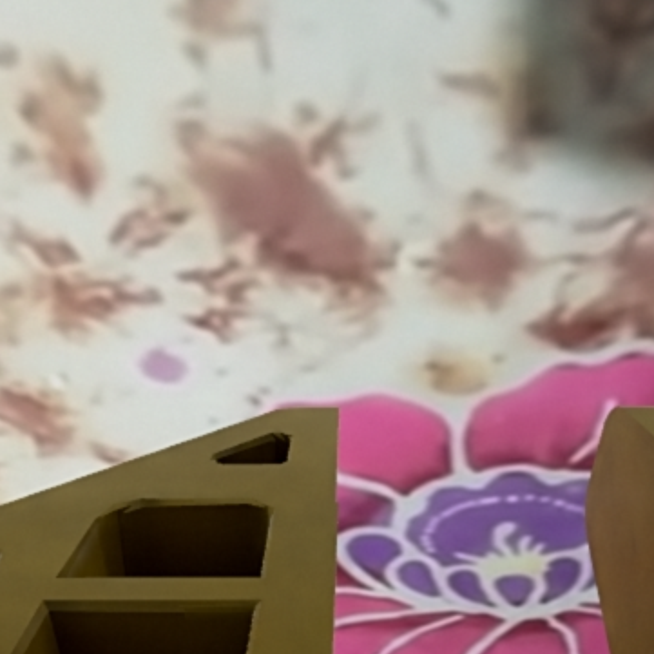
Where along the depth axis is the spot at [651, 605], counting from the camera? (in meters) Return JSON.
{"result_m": 0.075}
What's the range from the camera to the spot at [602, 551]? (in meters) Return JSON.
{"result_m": 0.086}
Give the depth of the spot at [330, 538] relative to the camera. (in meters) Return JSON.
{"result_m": 0.057}
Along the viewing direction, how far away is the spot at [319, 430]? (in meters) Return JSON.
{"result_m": 0.075}
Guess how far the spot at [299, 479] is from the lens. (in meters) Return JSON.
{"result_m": 0.066}
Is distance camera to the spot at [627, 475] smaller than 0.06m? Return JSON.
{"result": false}
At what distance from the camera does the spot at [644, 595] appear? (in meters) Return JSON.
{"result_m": 0.077}
